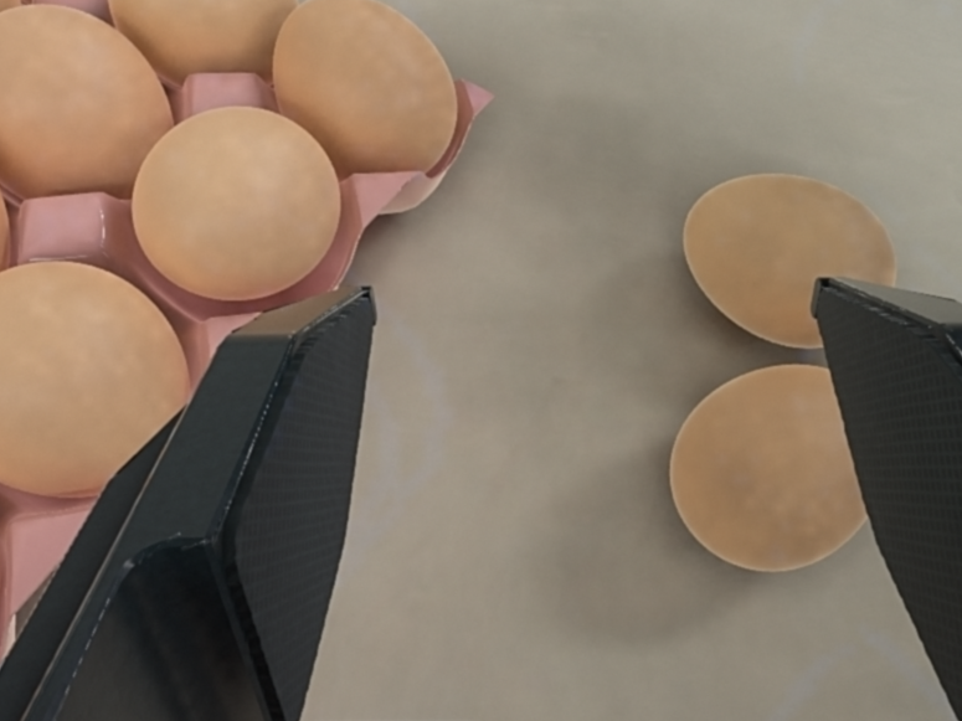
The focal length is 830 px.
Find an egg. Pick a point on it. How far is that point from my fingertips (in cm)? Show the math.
Where the fingertips would meet: at (591, 296), depth: about 11.0 cm
Egg: at (778, 225), depth: about 19.9 cm
Ahead = object depth - fingertip depth = 19.9 - 11.0 = 8.9 cm
Right of the fingertips: about 5.3 cm
Down from the fingertips: about -1.6 cm
Distance = sqrt(ahead^2 + right^2 + down^2) = sqrt(8.9^2 + 5.3^2 + (-1.6)^2) = 10.5 cm
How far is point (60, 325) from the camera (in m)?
0.141
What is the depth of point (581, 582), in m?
0.190
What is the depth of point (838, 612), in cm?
19.4
